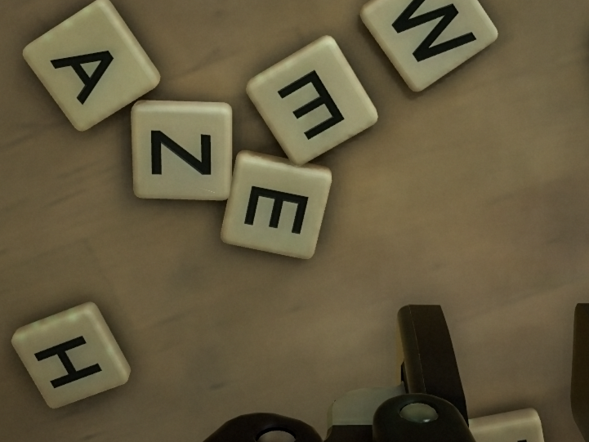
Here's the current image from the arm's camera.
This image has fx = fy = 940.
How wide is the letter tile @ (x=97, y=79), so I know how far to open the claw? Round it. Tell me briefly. About 2 centimeters, judging by the image.
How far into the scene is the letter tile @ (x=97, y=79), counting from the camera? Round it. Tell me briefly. About 18 centimeters.
